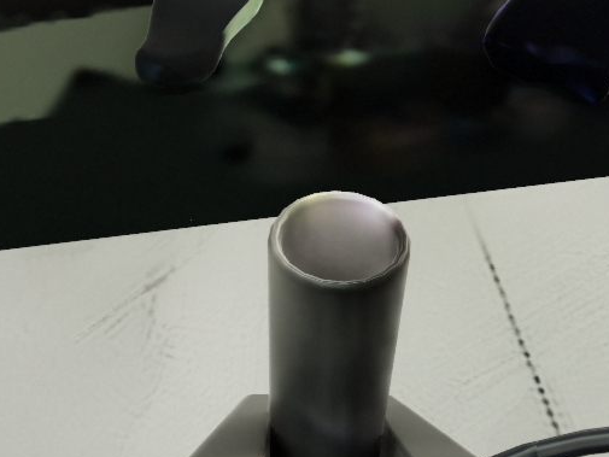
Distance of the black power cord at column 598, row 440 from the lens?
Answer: around 20.9 centimeters
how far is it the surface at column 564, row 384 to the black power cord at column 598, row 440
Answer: around 60.0 centimeters
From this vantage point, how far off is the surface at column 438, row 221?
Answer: around 89.6 centimeters
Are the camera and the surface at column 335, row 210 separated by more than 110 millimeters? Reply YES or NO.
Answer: NO
